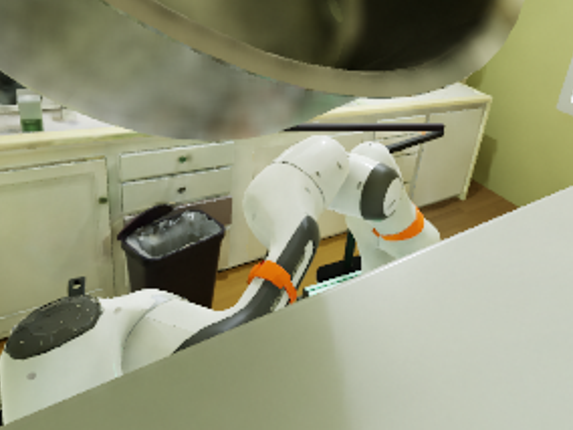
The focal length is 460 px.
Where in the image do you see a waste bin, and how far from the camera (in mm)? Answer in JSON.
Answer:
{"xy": [188, 273], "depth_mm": 2192}

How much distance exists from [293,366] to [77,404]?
0.128ft

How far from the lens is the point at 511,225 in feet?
0.51

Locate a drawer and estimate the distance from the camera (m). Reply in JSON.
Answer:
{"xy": [136, 162], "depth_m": 2.117}

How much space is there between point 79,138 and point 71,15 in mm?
2009

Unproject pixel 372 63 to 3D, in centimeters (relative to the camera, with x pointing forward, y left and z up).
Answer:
(16.8, -3.5, 5.8)

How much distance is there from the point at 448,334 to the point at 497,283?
0.03 meters

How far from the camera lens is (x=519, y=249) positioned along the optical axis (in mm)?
144

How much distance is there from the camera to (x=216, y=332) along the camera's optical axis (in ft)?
1.70

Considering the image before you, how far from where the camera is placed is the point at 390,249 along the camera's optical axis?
106.1 centimetres

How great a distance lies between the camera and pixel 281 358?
0.11m

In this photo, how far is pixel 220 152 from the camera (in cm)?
226.1

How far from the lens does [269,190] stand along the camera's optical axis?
0.67 metres

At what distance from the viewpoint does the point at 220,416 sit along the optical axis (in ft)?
0.34

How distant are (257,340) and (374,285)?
34 mm

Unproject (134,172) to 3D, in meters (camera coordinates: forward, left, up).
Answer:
(2.138, 0.539, 0.199)
